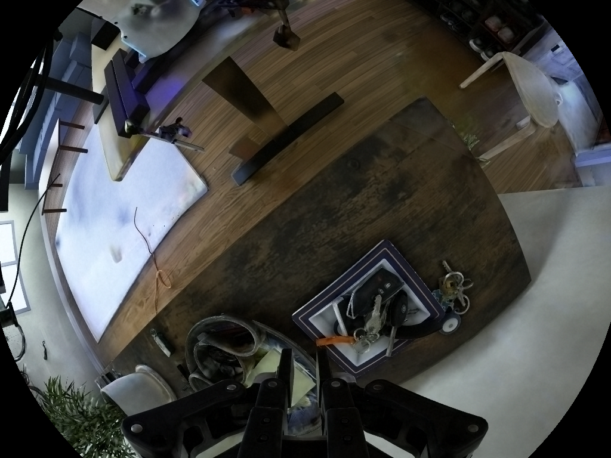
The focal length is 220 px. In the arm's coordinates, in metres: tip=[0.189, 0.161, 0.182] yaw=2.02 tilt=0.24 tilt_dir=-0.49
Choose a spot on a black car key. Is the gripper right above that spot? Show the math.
Black car key: at (402, 306)
Spot straight below the gripper: (328, 287)
Gap right in the picture ≈ 0.097 m
Gap up in the picture ≈ -0.022 m
Picture right, in the arm's axes = (cos(yaw), sin(yaw)) = (cos(2.02), sin(2.02)) = (-0.434, 0.901)
Picture up, in the arm's axes = (-sin(yaw), cos(yaw)) = (-0.901, -0.434)
Move = gap right × picture right + gap up × picture up = 0.097 × (-0.434, 0.901) + (-0.022) × (-0.901, -0.434) = (-0.022, 0.097) m
New position = tip + move = (0.189, 0.161) + (-0.022, 0.097) = (0.167, 0.258) m
Length of the move = √((-0.022)² + 0.097²) = 0.099 m
Lined up (within 0.02 m)? 0.099 ≥ 0.02, so no
